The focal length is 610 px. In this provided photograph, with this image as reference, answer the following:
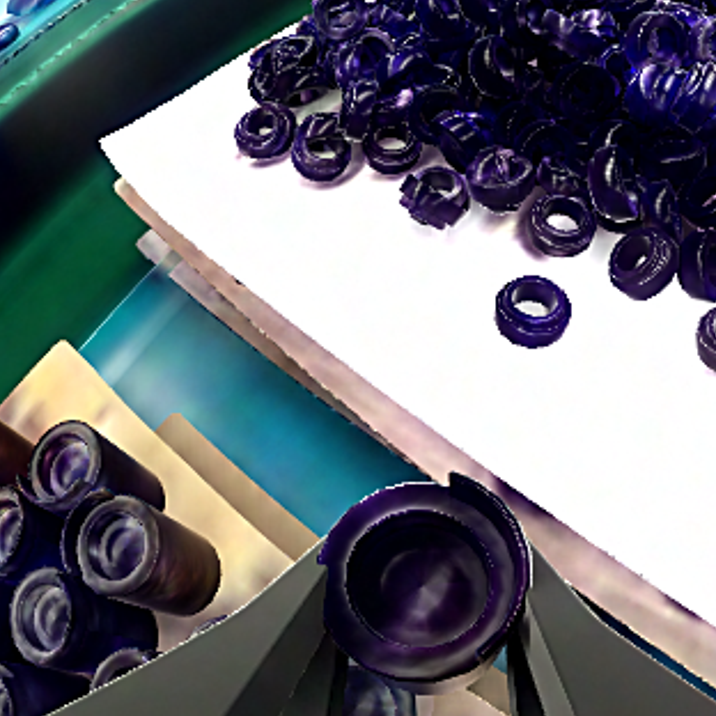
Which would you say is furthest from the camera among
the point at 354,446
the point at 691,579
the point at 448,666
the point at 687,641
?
the point at 354,446

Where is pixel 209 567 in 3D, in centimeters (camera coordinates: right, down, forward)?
(-4.9, 6.7, 18.6)

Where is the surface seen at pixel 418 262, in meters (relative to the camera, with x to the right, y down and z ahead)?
(0.021, -0.034, 0.214)

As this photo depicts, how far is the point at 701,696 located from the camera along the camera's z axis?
4.4 centimetres

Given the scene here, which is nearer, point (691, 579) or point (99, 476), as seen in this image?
point (691, 579)

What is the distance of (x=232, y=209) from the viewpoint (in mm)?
240

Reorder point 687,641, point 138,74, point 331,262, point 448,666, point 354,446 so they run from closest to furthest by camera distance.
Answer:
point 448,666 < point 687,641 < point 331,262 < point 354,446 < point 138,74

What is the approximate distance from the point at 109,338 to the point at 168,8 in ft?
1.42

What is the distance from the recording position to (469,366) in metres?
0.19

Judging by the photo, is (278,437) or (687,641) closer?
(687,641)

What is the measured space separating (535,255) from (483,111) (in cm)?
7.6

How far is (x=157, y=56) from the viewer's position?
19.87 inches

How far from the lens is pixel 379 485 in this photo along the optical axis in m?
0.26

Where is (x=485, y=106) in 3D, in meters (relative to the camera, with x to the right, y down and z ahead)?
(0.052, -0.106, 0.239)

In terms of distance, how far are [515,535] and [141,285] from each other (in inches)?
12.00

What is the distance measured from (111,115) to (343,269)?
1.209 feet

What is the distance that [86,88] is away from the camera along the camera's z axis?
0.50m

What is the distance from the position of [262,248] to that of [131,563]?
12.1 centimetres

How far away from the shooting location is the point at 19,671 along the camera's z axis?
0.15 meters

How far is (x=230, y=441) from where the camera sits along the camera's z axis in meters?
0.29

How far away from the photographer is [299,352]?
0.798ft

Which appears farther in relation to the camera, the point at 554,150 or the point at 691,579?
the point at 554,150

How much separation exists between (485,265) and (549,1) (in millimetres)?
110
